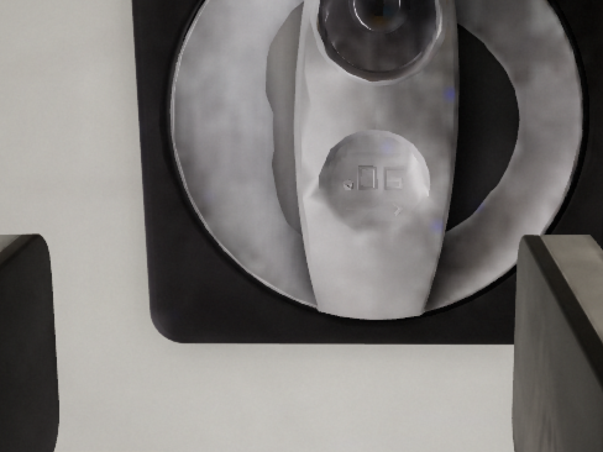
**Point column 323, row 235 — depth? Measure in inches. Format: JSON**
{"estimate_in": 7.2}

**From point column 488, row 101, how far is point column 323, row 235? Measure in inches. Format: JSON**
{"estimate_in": 1.5}

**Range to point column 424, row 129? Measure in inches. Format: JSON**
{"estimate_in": 6.9}

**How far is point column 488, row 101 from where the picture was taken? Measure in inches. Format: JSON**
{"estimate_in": 7.4}

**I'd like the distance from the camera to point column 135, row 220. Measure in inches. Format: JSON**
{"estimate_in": 7.9}

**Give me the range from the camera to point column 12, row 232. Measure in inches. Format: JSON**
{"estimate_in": 8.0}

